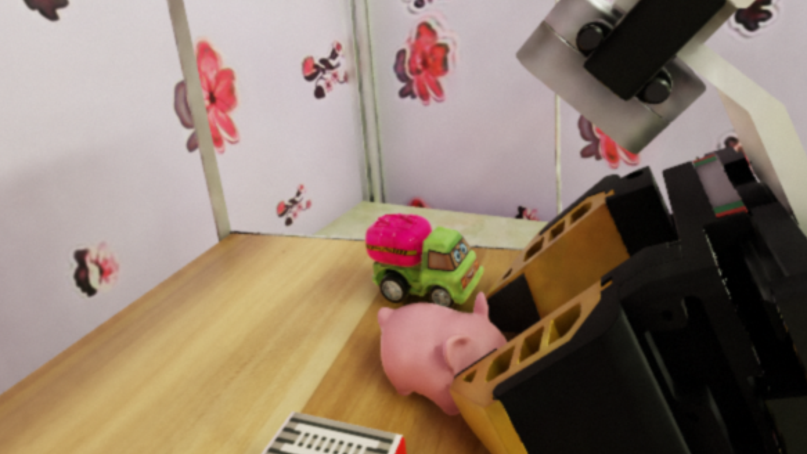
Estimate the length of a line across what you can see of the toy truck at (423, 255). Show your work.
True span ≈ 3.4 cm
Opposite edges: (420, 296), (427, 220)
Apparent span = sqrt((427 - 420)^2 + (296 - 220)^2) = 76 px
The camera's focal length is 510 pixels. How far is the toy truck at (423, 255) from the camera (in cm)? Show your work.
Depth = focal length * true span / apparent span = 510 * 3.4 / 76 = 22.8 cm
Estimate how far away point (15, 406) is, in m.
0.19
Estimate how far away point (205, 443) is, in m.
0.16
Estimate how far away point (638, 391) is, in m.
0.11
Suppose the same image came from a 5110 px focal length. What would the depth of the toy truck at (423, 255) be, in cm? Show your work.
Depth = focal length * true span / apparent span = 5110 * 3.4 / 76 = 228.6 cm
